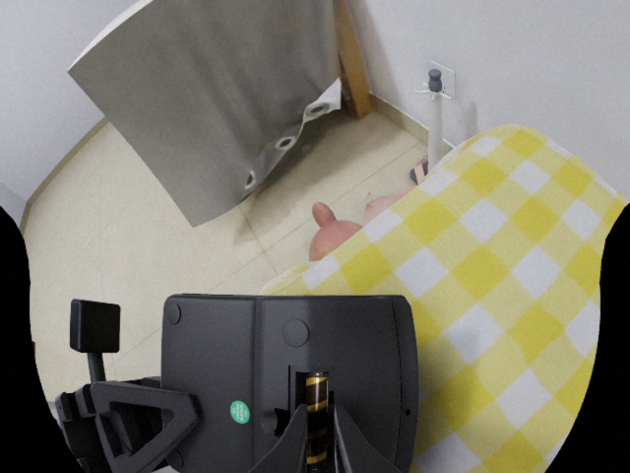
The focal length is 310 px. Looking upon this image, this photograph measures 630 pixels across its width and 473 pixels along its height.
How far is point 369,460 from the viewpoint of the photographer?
0.230 ft

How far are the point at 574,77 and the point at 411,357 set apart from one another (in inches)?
22.87

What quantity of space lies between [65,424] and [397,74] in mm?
1091

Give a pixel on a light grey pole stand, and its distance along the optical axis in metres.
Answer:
[436, 113], 0.688 metres

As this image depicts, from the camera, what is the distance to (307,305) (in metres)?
0.125

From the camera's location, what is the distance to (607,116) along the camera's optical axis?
1.103 feet

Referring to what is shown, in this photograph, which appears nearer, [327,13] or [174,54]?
[174,54]

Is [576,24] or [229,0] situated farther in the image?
[229,0]

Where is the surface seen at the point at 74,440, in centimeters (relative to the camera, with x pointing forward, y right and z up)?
(12.4, -15.5, -13.2)

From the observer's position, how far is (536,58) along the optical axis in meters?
0.408

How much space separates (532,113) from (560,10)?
0.257 meters

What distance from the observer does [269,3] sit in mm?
678

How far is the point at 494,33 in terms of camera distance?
45.7 cm

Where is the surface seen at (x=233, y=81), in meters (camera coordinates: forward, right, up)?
(0.786, -0.233, 0.445)

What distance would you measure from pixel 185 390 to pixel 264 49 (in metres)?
0.876

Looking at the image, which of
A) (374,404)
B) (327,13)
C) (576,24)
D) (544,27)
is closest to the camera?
(374,404)

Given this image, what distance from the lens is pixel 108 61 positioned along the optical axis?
580mm

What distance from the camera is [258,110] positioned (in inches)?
34.63
